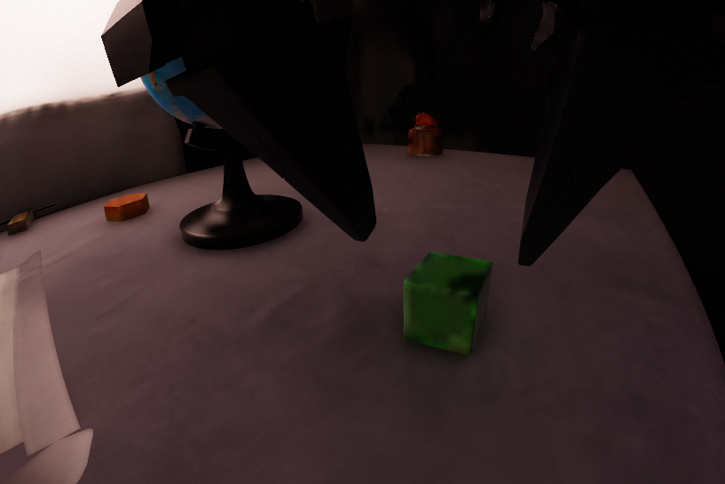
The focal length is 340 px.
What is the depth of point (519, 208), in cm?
27.5
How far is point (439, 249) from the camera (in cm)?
20.3
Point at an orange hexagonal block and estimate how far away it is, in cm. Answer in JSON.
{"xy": [129, 210], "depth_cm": 25.2}
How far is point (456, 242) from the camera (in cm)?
21.2
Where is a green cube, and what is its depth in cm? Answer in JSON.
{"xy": [434, 298], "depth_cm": 11.3}
